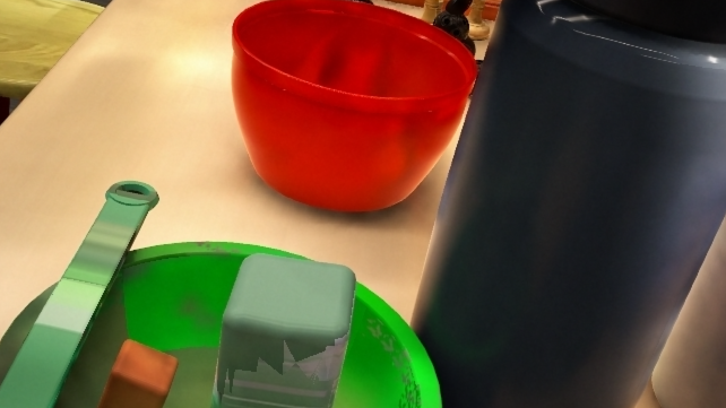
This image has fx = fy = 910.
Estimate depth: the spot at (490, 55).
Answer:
approximately 11.1 inches
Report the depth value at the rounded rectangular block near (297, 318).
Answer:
approximately 9.7 inches
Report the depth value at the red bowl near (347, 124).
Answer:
approximately 17.9 inches
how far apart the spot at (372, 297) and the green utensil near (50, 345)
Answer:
approximately 4.6 inches
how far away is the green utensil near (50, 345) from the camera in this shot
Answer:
approximately 11.0 inches
